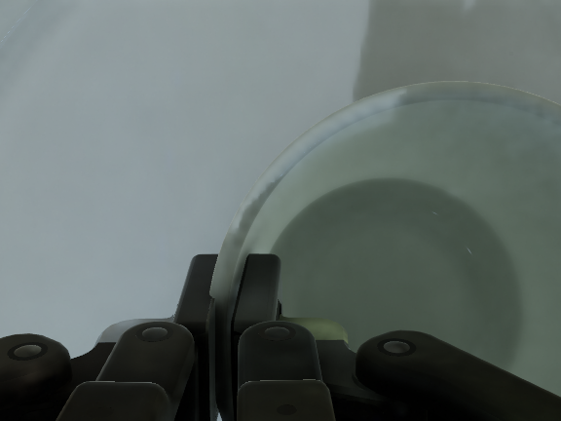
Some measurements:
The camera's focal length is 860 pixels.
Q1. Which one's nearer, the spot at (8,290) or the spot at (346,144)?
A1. That's the spot at (346,144).

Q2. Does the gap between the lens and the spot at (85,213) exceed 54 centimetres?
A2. no

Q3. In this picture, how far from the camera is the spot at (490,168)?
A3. Roughly 20 centimetres from the viewpoint.

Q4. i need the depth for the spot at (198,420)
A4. I'd say 14 centimetres.

